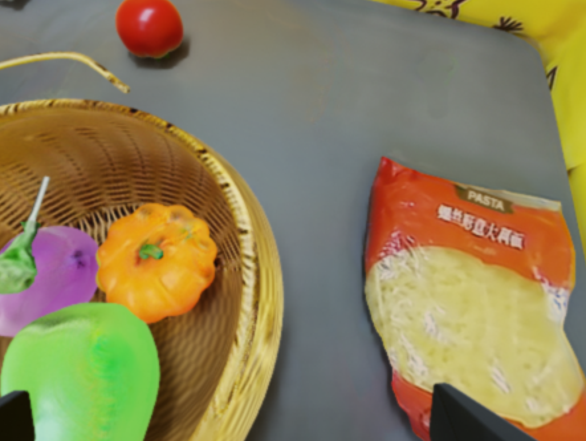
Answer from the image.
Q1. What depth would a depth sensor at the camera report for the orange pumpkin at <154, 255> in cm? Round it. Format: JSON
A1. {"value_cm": 20}

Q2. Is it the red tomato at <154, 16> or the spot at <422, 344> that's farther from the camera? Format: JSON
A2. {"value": "red tomato at <154, 16>"}

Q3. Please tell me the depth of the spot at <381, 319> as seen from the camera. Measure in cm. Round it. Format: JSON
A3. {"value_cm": 27}

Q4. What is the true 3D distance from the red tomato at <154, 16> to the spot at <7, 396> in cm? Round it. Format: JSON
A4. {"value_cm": 34}

